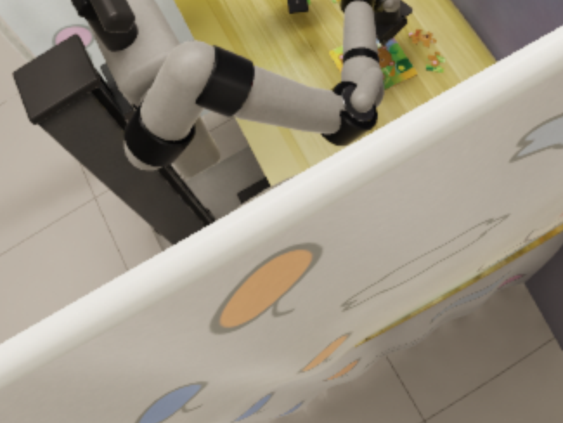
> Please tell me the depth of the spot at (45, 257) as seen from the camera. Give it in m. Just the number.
2.20
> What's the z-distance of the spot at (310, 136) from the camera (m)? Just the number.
1.39
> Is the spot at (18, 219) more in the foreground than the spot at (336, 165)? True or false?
False
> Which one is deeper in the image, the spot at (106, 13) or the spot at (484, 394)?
spot at (484, 394)
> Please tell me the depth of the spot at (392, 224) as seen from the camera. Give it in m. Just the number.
0.49
